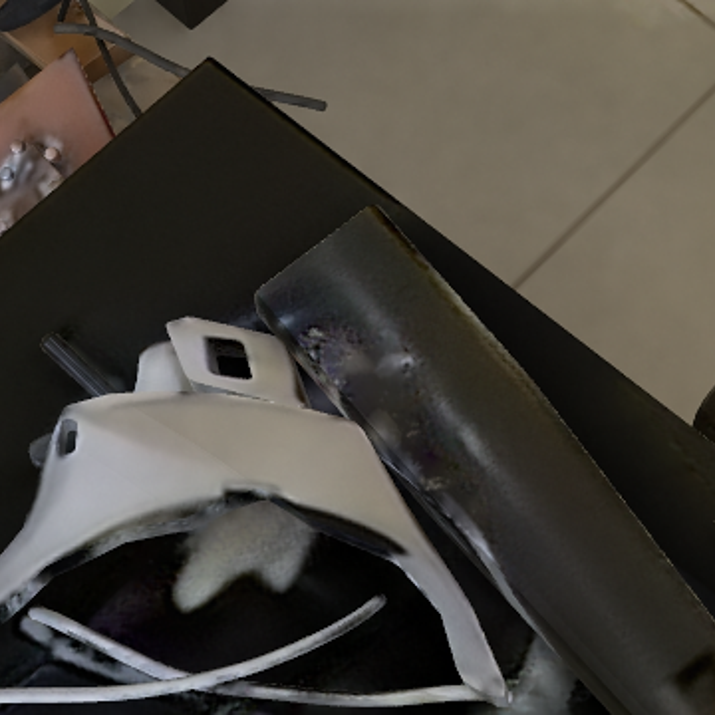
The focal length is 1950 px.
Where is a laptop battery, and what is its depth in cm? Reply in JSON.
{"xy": [634, 624], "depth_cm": 51.6}
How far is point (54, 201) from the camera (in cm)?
58.5
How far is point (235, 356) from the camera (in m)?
0.557
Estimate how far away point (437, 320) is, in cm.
55.2
